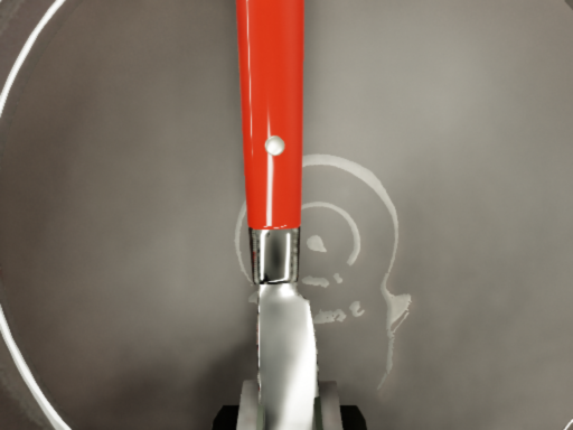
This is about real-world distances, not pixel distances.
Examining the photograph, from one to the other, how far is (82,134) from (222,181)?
5.0cm

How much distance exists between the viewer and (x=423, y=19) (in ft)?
0.47

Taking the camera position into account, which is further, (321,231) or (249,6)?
(321,231)

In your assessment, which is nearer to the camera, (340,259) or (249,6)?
(249,6)

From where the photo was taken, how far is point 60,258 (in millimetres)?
161

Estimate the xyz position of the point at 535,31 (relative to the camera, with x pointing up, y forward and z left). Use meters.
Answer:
(0.058, 0.145, -0.079)

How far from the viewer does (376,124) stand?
0.15m

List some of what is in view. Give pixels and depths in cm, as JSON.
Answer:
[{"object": "knife", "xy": [283, 52], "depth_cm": 10.9}]

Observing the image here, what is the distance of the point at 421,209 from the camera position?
0.15 m

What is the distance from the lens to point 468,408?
16.6cm

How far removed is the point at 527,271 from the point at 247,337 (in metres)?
0.10

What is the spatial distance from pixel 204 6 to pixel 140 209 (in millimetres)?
70

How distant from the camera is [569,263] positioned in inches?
6.16

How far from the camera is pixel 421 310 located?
0.16 meters

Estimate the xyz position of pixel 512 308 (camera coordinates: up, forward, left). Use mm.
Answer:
(-33, 159, -79)

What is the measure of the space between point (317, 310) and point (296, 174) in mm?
65

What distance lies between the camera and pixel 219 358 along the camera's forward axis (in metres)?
0.17
